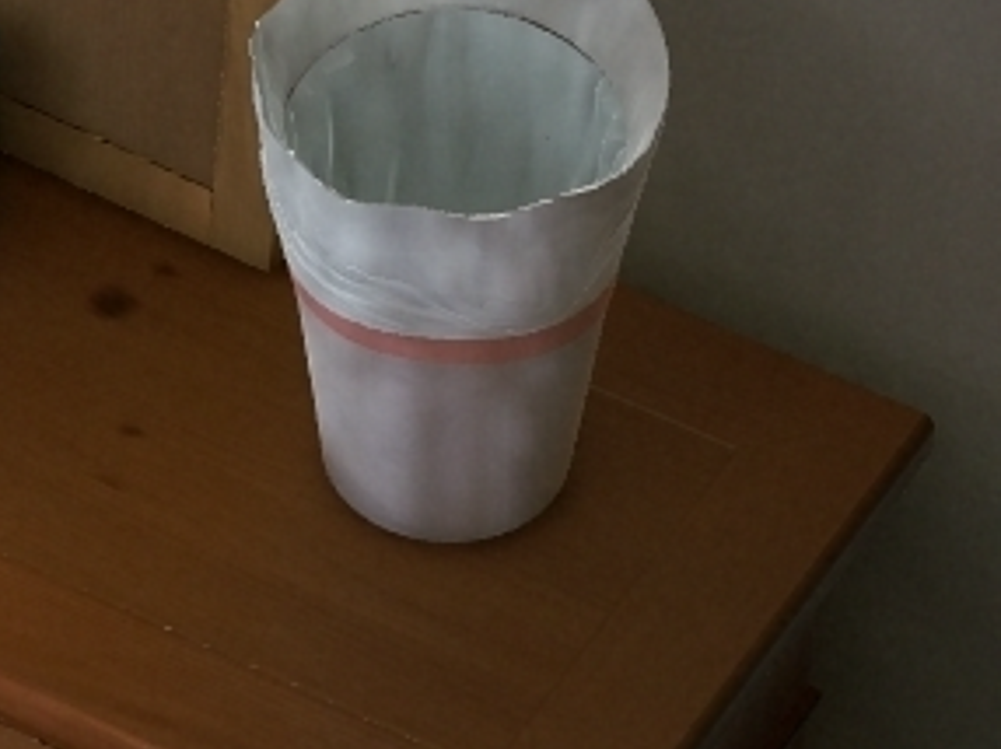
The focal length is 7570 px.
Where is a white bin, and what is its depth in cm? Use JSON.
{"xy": [435, 141], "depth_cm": 450.7}
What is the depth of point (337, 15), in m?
4.429
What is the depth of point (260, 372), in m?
4.635
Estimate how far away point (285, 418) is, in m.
4.609
